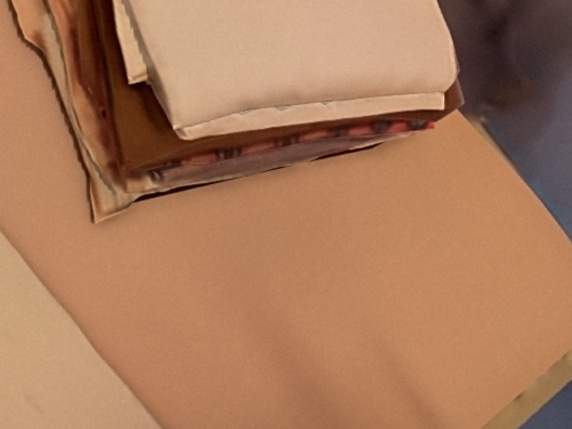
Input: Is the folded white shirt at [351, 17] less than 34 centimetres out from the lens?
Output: nope
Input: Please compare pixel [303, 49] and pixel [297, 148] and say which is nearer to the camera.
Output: pixel [303, 49]
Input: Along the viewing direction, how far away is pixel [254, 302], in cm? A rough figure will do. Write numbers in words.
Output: fifty-one centimetres
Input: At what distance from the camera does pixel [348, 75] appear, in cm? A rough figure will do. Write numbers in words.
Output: forty-five centimetres
